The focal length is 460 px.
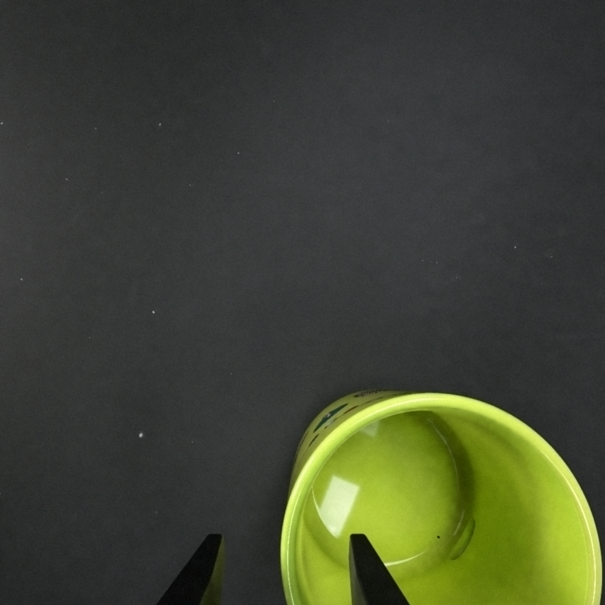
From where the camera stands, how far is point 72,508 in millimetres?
214

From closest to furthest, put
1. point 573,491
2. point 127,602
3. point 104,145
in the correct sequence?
point 573,491
point 127,602
point 104,145

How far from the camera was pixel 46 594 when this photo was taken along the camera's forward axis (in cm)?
20.8

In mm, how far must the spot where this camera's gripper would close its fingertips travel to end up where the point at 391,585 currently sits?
33

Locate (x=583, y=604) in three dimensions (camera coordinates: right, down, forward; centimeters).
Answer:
(7.4, 8.0, 12.0)

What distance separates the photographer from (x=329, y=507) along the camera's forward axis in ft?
0.670

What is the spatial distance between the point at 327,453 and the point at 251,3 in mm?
250

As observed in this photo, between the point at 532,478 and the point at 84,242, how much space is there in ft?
0.731

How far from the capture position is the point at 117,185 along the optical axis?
239 mm

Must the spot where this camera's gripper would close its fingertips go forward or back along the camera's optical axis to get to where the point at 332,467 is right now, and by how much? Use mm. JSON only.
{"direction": "forward", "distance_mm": 80}

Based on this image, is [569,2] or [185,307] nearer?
[185,307]

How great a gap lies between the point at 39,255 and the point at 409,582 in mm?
233

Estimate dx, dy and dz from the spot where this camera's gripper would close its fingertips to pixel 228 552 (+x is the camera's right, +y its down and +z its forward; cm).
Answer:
(-3.0, 4.8, 8.4)

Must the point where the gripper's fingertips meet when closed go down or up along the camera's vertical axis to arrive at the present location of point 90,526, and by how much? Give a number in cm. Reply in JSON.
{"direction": "down", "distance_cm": 3.7}

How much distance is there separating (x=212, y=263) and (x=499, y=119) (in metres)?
0.171

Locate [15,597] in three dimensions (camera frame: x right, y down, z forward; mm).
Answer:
(-131, 135, 208)

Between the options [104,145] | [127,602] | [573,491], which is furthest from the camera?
[104,145]

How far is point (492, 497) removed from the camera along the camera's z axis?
0.181 m

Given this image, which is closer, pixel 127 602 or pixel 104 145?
pixel 127 602

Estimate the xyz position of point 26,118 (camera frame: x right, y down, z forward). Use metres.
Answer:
(-0.149, -0.099, 0.246)

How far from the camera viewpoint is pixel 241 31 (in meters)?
0.254

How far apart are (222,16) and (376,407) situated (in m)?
0.238

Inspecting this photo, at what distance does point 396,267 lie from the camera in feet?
0.760

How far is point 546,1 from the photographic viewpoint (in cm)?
25.6

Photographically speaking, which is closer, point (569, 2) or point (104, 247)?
point (104, 247)

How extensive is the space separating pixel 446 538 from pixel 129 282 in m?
0.193

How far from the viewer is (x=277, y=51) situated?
25.1 centimetres
